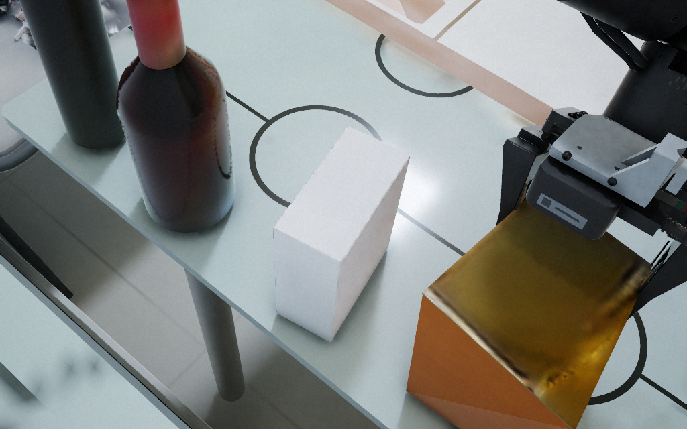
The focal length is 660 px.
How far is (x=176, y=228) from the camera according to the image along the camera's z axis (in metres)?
0.52

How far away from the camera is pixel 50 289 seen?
117.6cm

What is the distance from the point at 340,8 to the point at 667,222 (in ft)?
1.53

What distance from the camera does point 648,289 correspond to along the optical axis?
0.38m

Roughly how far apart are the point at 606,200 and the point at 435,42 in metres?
0.40

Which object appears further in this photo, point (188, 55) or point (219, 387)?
point (219, 387)

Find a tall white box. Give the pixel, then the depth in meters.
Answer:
[321, 260], 0.395 meters

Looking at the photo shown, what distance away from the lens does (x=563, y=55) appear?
672 millimetres

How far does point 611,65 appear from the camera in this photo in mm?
668

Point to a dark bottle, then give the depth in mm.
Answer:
[178, 199], 486 mm

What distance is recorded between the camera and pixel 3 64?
1.01 meters

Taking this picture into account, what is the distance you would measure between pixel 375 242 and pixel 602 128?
179 millimetres

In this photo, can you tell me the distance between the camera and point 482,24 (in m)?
0.69

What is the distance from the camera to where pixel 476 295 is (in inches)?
14.82

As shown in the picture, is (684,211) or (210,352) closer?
(684,211)

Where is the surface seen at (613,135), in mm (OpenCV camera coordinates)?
(136, -40, 334)

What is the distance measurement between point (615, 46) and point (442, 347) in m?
0.20

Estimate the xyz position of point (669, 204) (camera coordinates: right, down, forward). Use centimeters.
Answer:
(17.3, -0.5, 35.2)

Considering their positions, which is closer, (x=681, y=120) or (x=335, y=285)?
(x=681, y=120)
